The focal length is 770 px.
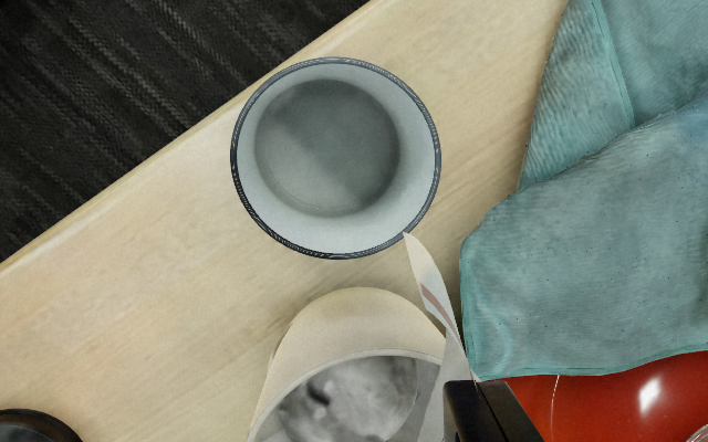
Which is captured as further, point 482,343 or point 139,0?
point 139,0

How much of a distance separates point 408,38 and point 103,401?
0.228 m

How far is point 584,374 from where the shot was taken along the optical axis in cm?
35.7

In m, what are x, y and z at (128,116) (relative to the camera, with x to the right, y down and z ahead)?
(-0.382, -0.177, 1.314)

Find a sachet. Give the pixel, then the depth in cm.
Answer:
[419, 260], 19.7 cm

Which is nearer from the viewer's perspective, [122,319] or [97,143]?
[122,319]

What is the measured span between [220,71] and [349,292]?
1.017 m

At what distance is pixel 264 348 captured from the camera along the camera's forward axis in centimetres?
37.8

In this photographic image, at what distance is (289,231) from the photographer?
0.945 feet

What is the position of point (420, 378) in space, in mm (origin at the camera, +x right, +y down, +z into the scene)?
(33, 78, 382)

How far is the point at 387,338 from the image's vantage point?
27.0 cm

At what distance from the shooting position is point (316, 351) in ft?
0.896

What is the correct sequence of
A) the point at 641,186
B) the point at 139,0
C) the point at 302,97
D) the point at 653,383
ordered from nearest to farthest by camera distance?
the point at 641,186 → the point at 302,97 → the point at 653,383 → the point at 139,0

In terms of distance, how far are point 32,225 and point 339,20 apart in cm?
63.5

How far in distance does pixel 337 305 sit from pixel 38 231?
1147 millimetres

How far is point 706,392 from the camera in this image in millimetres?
391

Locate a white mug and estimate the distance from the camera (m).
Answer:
(349,123), 0.358 m

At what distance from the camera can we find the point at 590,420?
15.43 inches

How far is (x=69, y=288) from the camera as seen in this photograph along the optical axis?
36.7 centimetres
